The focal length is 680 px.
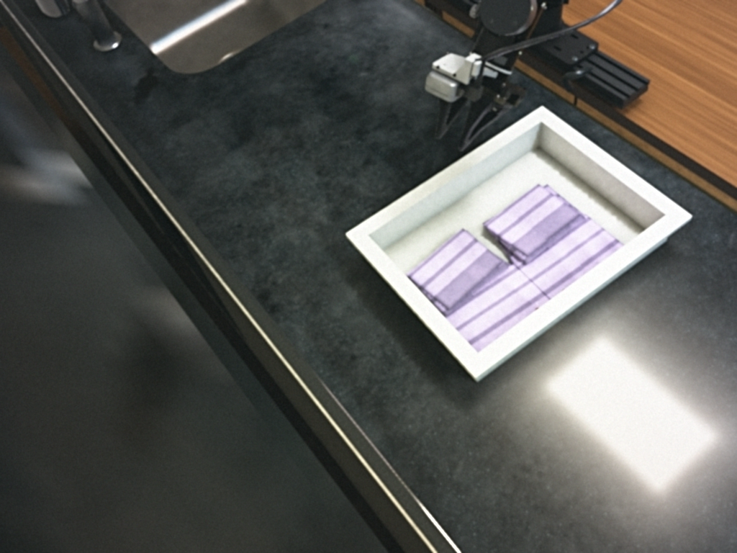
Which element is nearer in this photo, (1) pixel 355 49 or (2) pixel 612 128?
(1) pixel 355 49

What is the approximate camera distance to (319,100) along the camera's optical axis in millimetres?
1199

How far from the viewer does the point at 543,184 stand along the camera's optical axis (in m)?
1.023

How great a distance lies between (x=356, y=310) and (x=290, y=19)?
98.7cm

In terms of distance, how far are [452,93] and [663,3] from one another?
26.27 inches

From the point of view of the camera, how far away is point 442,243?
99.1 centimetres

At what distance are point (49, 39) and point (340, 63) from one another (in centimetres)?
64.5

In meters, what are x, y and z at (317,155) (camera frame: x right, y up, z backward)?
(-0.084, 0.200, -1.127)

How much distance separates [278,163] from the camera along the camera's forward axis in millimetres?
1130

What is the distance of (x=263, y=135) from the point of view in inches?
46.12

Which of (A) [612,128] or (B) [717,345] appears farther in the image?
(A) [612,128]

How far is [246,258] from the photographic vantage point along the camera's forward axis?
1.031 m

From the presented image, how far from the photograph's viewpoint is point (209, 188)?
1.121 metres

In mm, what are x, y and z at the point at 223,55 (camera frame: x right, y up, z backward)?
(-348, 530, -1630)

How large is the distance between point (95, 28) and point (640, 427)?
1202 mm

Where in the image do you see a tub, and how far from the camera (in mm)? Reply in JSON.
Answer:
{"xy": [558, 150], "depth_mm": 1027}

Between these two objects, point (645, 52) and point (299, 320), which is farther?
point (645, 52)

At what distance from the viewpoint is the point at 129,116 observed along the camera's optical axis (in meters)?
1.247
